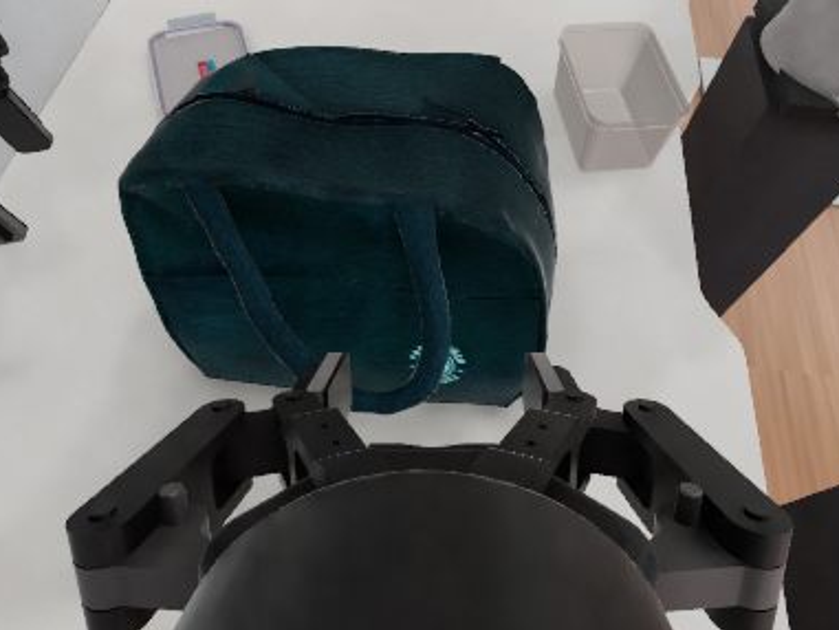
- How wide do my fingers need to spread to hold the clear lunch box @ (602, 109)? In inches, please. No need to be exact. Number only.
= 4
- Give me the direct distance from the dark teal bag @ (322, 258) to the clear lunch box @ (602, 109). In inches, please. No need to be exact. Number only.
= 14
